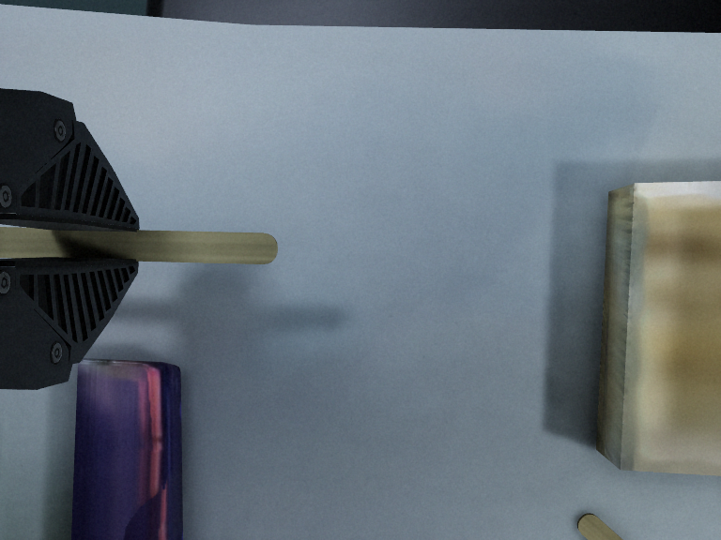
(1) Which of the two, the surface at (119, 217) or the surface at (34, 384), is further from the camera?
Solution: the surface at (119, 217)
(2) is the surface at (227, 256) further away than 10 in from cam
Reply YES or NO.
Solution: NO
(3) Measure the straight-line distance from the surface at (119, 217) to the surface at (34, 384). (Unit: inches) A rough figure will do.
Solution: 2 in
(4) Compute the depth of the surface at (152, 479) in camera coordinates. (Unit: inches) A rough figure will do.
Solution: 10 in
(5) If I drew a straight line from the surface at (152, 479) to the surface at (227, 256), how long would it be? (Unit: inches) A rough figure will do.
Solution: 5 in
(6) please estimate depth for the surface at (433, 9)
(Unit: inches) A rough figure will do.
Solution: 16 in
